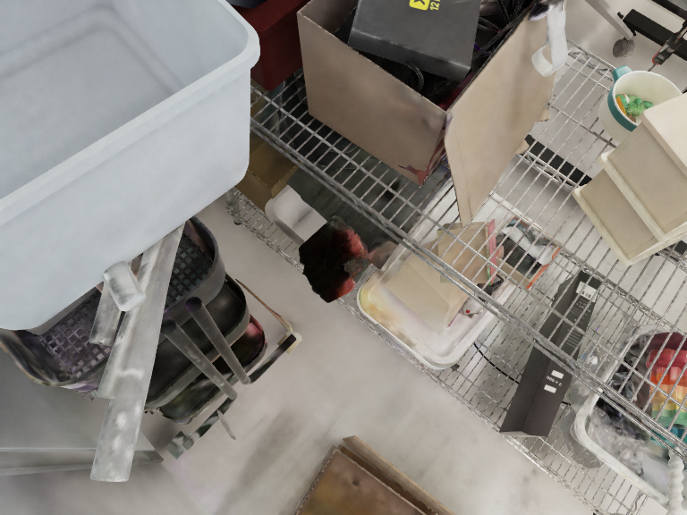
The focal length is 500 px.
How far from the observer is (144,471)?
3.748 ft

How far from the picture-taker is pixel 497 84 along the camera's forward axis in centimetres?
71.1

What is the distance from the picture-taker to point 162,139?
498 mm

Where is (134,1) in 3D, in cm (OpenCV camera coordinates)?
(-29.0, -35.6, 69.9)

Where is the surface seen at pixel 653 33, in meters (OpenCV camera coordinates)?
(1.148, -0.830, 1.862)

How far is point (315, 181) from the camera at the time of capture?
1.232 m

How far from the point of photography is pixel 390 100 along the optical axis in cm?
69.3

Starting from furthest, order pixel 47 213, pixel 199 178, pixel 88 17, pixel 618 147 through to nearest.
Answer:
1. pixel 88 17
2. pixel 618 147
3. pixel 199 178
4. pixel 47 213

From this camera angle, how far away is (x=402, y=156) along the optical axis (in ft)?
2.598

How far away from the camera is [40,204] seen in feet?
1.437

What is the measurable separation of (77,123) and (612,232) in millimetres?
827

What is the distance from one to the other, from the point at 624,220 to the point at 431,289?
425 mm

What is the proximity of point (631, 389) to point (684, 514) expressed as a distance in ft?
0.882

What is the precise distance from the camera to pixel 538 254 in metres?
1.175

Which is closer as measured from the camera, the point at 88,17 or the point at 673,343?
the point at 88,17

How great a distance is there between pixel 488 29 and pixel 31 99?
2.176ft

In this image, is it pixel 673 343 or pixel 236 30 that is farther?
pixel 673 343
